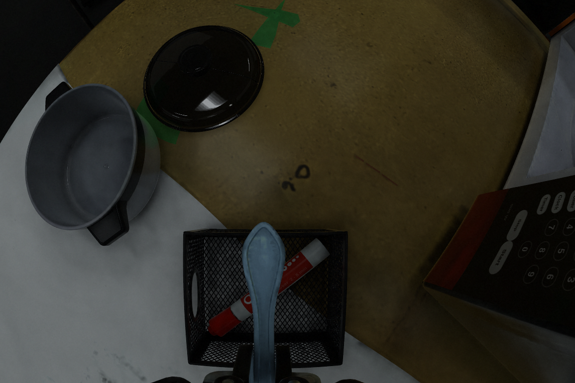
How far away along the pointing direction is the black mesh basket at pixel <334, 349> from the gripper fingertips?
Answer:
roughly 0.067 m
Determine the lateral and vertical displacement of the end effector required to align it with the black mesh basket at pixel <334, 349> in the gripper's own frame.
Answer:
right 0.052 m; down 0.027 m
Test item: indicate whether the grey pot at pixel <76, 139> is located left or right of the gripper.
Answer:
left
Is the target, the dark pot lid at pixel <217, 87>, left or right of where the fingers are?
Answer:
left
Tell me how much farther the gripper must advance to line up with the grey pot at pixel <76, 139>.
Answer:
roughly 0.099 m
